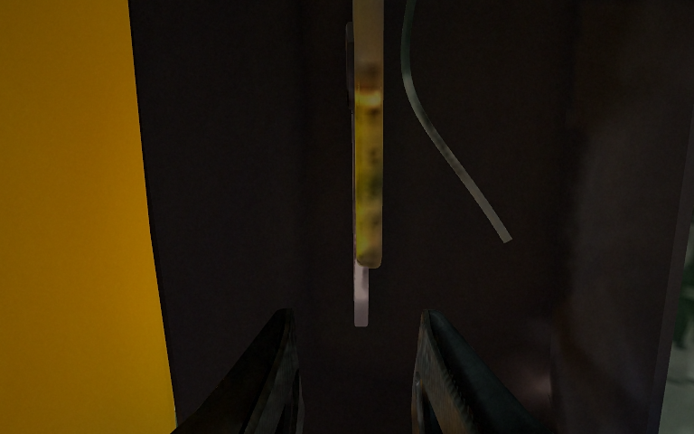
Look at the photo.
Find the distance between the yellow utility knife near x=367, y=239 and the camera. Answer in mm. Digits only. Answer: 218
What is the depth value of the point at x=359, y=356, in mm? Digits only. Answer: 268
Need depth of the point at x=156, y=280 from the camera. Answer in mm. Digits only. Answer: 168
